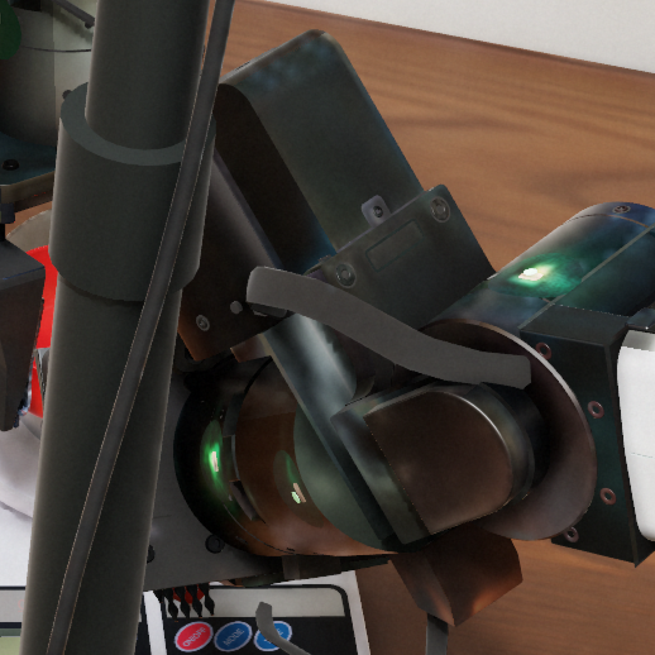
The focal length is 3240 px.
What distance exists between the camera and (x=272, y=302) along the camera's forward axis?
731 mm

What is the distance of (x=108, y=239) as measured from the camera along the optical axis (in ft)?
2.02

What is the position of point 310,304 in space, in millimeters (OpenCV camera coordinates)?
(-4, -5, 725)

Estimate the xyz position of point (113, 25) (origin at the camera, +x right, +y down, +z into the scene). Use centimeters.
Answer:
(-4.0, -5.6, 59.7)

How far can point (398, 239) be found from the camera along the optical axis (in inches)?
30.89

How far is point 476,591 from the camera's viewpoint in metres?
0.80

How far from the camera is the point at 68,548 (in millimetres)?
669

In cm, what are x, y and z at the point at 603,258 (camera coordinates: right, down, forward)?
(6.4, -1.6, 75.1)

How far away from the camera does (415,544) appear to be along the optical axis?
797mm

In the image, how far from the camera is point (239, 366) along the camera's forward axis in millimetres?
866

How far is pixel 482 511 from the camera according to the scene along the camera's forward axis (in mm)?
736

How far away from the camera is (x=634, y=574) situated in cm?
123.8
